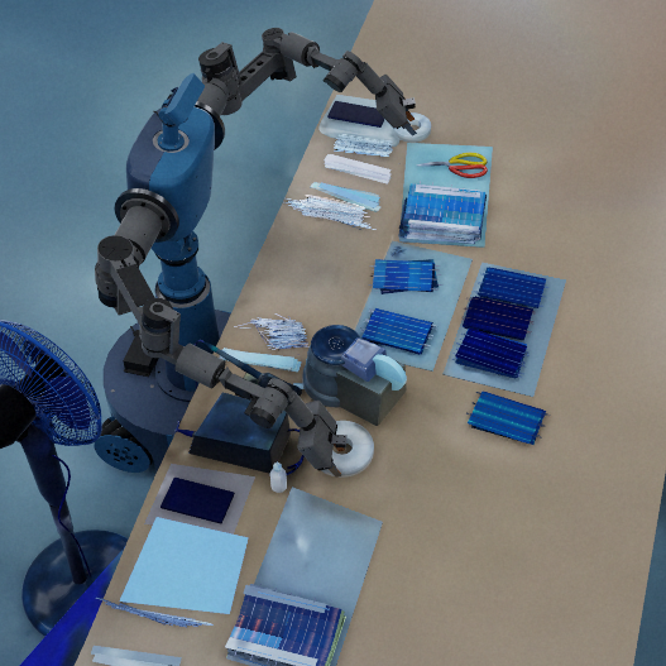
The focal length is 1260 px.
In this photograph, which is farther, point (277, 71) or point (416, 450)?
point (277, 71)

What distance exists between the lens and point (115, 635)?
2.771 m

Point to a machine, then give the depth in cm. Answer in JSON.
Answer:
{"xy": [353, 362], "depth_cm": 306.1}

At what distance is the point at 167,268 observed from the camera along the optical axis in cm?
348.6

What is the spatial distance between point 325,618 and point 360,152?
1.591 metres

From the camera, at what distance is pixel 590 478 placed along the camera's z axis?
3023mm

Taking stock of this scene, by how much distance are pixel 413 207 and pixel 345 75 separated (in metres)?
0.444

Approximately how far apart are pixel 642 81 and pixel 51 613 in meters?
2.452

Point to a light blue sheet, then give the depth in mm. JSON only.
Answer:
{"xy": [183, 565], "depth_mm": 2881}

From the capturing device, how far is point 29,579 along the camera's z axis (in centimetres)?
367.4

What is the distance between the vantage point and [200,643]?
2753 mm

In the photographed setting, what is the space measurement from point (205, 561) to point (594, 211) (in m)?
1.559

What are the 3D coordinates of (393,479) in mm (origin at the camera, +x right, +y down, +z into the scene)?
(146, 354, 3031)

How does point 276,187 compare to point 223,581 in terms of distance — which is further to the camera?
point 276,187

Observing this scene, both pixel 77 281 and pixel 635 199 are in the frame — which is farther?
pixel 77 281

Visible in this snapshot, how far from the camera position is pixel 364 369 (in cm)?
304.1

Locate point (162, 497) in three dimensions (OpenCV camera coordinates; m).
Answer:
(-0.409, 0.394, 3.007)

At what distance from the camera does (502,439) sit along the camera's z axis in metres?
3.104

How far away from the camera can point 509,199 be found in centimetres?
367.5
